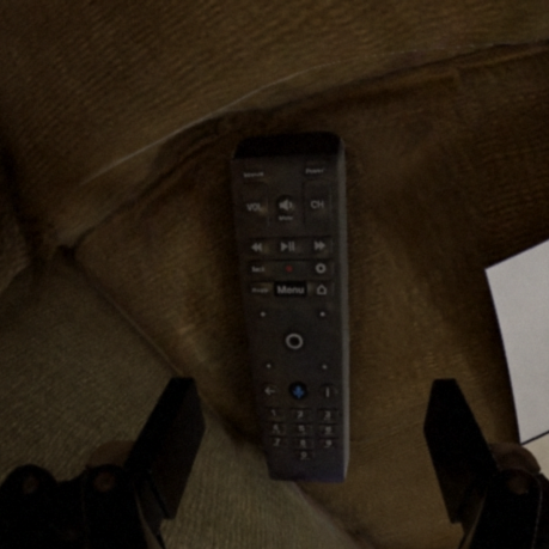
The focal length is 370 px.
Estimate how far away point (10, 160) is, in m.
0.128
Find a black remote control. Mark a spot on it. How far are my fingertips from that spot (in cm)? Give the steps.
Where the fingertips would meet: at (313, 391), depth: about 11.3 cm
Black remote control: at (299, 421), depth: about 17.7 cm
Ahead = object depth - fingertip depth = 17.7 - 11.3 = 6.4 cm
Right of the fingertips: about -0.9 cm
Down from the fingertips: about 3.4 cm
Distance = sqrt(ahead^2 + right^2 + down^2) = sqrt(6.4^2 + (-0.9)^2 + 3.4^2) = 7.3 cm
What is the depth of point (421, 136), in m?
0.151
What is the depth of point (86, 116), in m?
0.124
